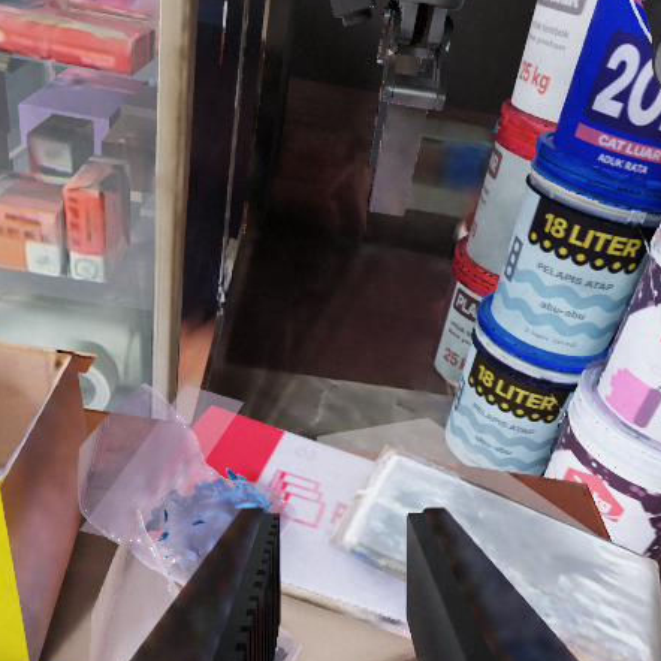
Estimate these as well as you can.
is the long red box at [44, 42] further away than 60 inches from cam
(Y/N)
N.
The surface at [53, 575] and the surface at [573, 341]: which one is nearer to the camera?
The surface at [53, 575].
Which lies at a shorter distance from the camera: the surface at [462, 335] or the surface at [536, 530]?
The surface at [536, 530].
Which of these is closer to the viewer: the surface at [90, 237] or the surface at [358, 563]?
The surface at [358, 563].
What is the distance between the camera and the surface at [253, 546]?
4.0 inches.
